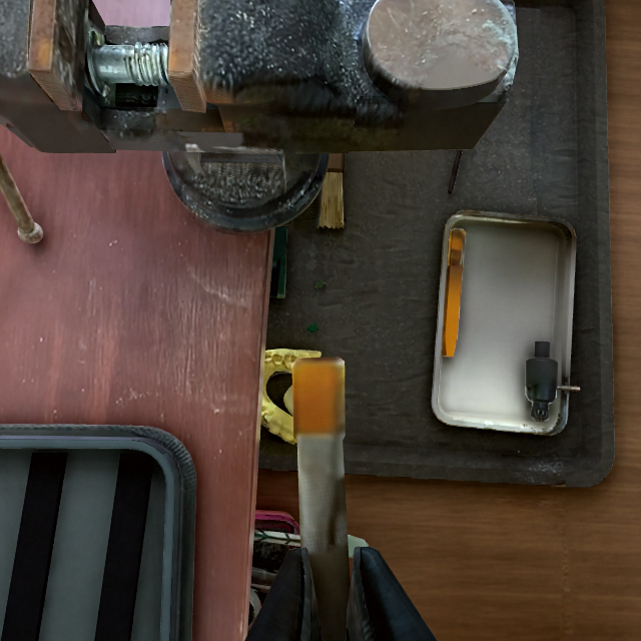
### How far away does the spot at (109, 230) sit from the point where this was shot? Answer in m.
0.208 metres or so.

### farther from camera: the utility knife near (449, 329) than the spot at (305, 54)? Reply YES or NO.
YES

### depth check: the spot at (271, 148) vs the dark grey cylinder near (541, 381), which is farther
The dark grey cylinder near (541, 381), it's more distant.

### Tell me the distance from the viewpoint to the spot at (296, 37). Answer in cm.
The camera is 12.6 centimetres from the spot at (296, 37).

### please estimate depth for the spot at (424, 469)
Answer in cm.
Approximately 34.6 centimetres.

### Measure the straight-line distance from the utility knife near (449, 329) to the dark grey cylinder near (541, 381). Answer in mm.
Best guess: 69 millimetres.

